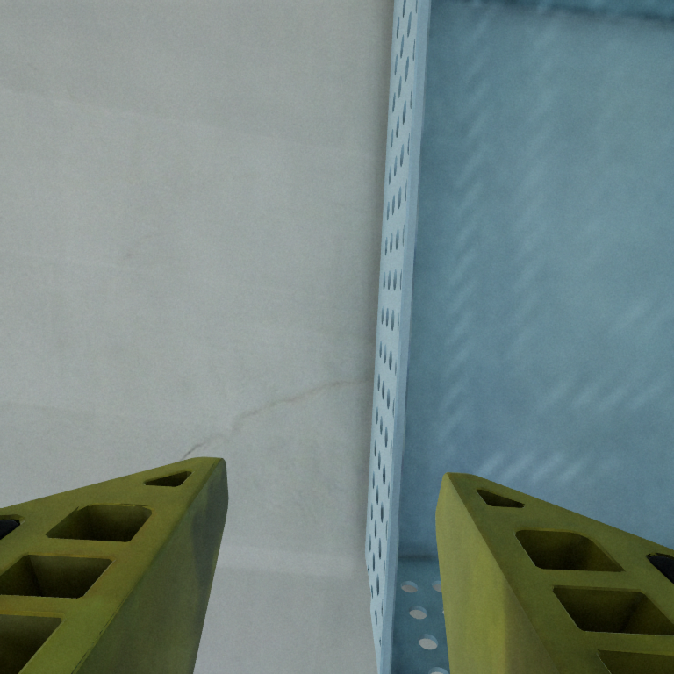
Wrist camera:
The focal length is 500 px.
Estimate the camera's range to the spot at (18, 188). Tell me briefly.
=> Around 22.3 centimeters.
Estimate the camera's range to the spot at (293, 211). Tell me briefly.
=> Around 23.4 centimeters.
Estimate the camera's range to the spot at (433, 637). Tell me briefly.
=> Around 20.4 centimeters.
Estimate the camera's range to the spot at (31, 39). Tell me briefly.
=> Around 21.7 centimeters.
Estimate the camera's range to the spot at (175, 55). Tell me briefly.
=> Around 22.3 centimeters.
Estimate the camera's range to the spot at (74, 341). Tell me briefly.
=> Around 23.1 centimeters.
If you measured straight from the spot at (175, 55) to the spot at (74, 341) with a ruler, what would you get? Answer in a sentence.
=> The distance is about 13.7 centimeters.
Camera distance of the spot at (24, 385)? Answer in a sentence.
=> It's 23.1 centimeters away.
